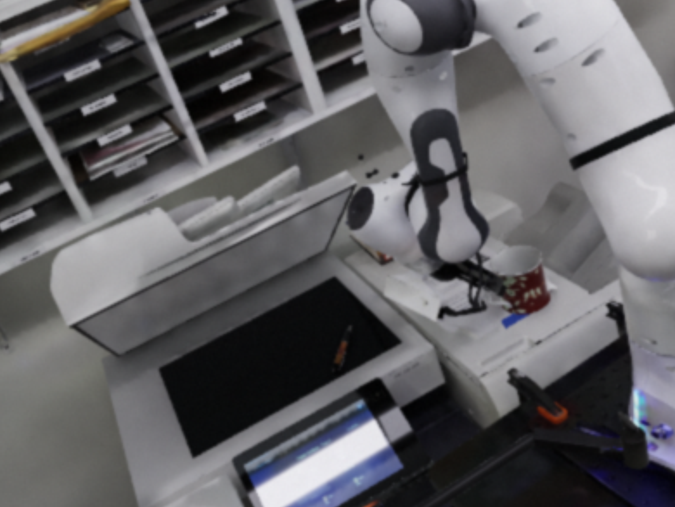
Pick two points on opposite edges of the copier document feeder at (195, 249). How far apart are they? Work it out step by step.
Physical span ≈ 54.3 cm
Opposite edges: (63, 316), (349, 173)
Span in pixels = √((349 − 63)² + (316 − 173)²) = 320 px
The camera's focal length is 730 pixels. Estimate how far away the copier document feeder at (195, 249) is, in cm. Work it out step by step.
Depth = focal length × physical span / span in pixels = 730 × 54.3 / 320 = 123.9 cm
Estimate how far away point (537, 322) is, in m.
1.310
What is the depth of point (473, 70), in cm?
190.5
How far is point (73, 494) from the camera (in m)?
1.882
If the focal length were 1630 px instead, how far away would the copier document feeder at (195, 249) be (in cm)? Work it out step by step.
Depth = focal length × physical span / span in pixels = 1630 × 54.3 / 320 = 276.6 cm
